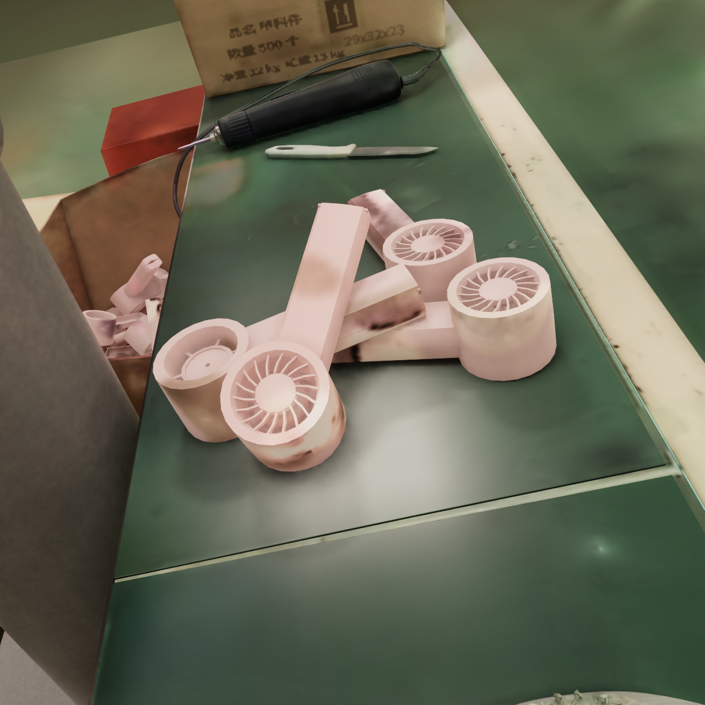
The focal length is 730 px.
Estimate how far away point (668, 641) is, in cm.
30.6
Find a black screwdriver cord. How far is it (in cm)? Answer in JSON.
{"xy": [418, 75], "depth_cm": 79.3}
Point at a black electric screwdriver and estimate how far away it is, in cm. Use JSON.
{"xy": [374, 90], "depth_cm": 77.6}
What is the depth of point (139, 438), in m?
0.466
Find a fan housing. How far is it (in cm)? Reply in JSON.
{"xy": [288, 419], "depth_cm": 39.3}
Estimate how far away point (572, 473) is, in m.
0.380
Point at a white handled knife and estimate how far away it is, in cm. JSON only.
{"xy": [330, 154], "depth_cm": 71.8}
